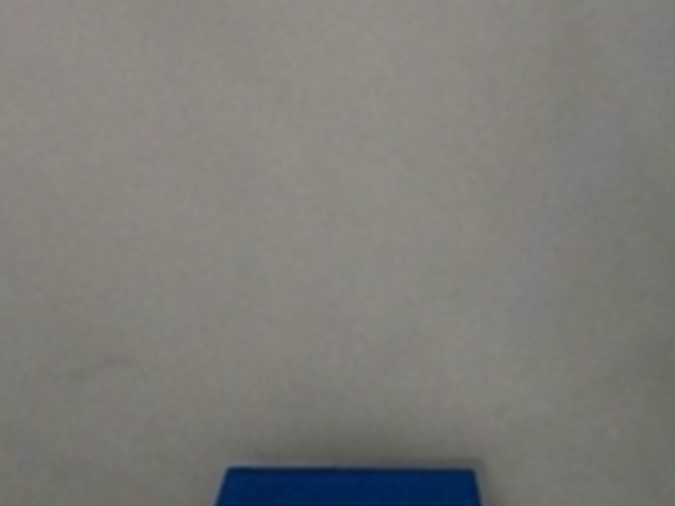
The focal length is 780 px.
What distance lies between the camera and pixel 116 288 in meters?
0.150

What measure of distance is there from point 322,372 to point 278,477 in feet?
0.079

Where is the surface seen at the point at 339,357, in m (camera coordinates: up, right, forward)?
(-0.021, 0.001, 0.151)

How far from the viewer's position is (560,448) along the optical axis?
0.506ft

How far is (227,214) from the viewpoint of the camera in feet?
0.474

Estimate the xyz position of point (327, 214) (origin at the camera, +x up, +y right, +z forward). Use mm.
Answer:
(7, -2, 143)

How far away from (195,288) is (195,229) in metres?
0.012

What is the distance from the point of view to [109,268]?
5.86 inches

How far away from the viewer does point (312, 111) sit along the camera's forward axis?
0.138 meters

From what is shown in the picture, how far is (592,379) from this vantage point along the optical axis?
0.149 meters

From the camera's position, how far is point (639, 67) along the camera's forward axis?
0.133m

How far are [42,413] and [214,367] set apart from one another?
1.47 inches

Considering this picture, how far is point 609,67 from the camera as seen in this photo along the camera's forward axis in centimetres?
13.3

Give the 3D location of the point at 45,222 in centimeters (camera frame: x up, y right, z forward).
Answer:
(0.5, -5.4, 14.7)

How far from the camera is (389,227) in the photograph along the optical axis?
0.143 m
